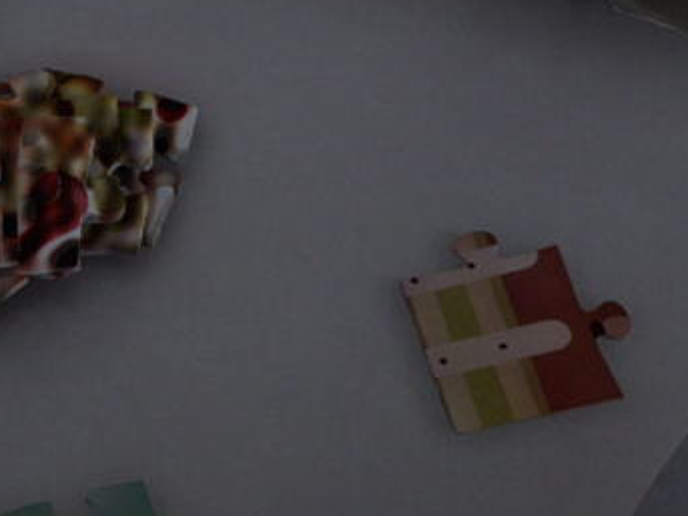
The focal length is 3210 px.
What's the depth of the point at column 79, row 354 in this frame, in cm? 85.5 centimetres
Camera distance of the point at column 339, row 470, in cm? 83.3 centimetres
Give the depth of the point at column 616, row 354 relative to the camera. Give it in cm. 85.7 centimetres
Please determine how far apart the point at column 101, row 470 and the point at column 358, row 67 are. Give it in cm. 15.4 centimetres
